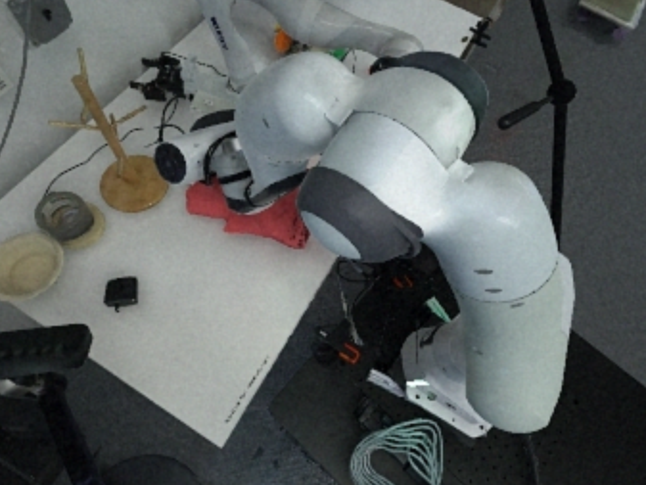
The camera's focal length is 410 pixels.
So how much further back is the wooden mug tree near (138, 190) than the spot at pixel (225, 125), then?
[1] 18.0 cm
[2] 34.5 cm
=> 2
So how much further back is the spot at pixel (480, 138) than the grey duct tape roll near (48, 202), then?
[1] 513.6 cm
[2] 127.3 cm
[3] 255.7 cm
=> 2
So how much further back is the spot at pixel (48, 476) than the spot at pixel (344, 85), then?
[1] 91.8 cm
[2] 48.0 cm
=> 1
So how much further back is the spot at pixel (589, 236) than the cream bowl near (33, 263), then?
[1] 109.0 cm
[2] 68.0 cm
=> 1
